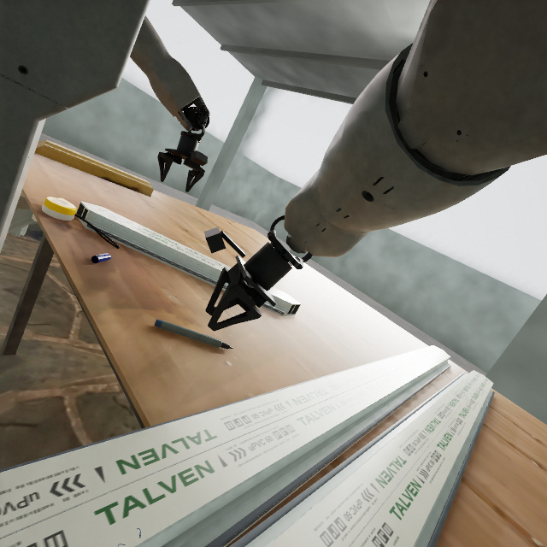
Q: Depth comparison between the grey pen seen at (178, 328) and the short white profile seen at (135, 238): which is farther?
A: The short white profile
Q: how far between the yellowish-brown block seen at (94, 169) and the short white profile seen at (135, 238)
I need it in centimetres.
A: 72.8 cm
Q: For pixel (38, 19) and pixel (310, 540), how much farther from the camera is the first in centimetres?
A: 7.7 cm
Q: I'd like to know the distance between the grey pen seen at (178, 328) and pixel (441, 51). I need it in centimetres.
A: 46.7 cm
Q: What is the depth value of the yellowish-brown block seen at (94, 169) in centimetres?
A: 129.4 cm
